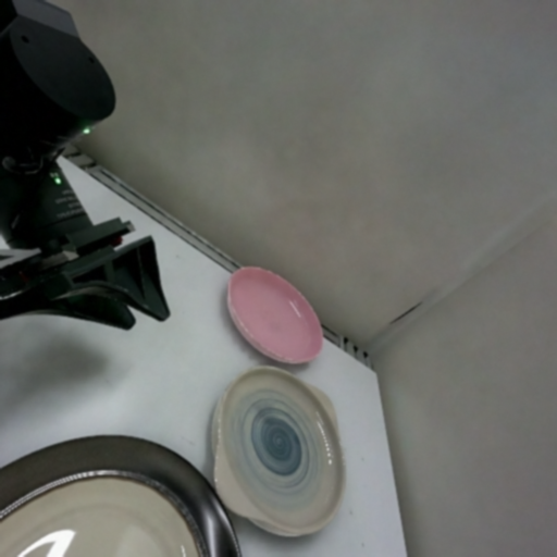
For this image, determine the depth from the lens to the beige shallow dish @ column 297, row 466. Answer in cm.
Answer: about 38.2 centimeters
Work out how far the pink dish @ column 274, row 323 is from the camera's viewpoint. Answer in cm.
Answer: about 55.7 centimeters
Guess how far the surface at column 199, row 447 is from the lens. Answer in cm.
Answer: about 33.7 centimeters
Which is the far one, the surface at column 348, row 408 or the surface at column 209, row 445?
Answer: the surface at column 348, row 408
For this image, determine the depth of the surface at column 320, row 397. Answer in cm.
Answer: about 46.1 centimeters
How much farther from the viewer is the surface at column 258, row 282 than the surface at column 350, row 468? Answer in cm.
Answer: about 15.9 centimeters
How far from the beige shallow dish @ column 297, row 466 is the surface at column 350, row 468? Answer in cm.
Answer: about 11.0 centimeters
